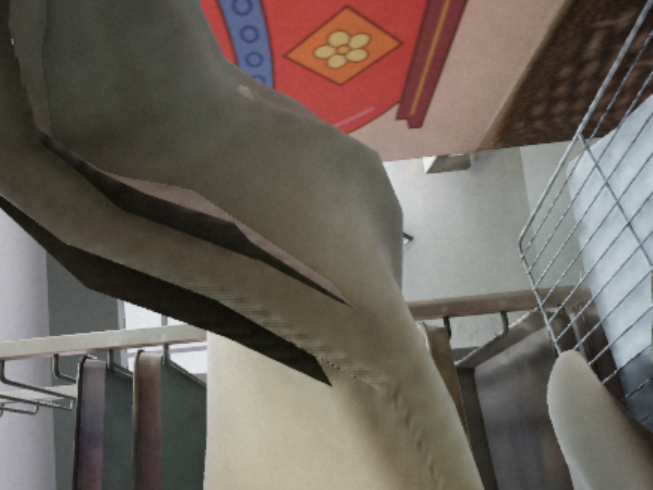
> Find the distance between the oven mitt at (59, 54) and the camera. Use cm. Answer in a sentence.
The oven mitt at (59, 54) sits 5.1 centimetres from the camera.
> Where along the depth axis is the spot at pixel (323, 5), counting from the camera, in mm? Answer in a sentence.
From the lens, the spot at pixel (323, 5) is about 426 millimetres away.
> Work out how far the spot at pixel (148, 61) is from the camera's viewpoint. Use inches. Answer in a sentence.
The estimated depth of the spot at pixel (148, 61) from the camera is 2.5 inches.
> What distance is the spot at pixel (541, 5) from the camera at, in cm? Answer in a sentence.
From the viewpoint of this photo, the spot at pixel (541, 5) is 46.3 centimetres away.
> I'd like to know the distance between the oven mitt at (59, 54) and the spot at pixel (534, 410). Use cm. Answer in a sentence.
Measured in 3D, the distance from the oven mitt at (59, 54) to the spot at pixel (534, 410) is 114.3 centimetres.
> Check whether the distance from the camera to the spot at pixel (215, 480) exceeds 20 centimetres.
Nope
